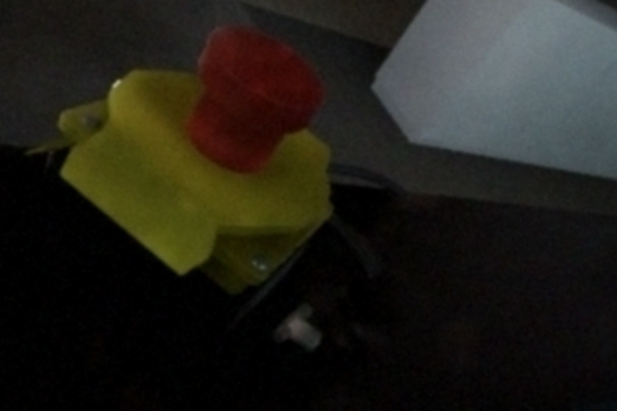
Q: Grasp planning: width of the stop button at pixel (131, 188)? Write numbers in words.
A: Eighty millimetres
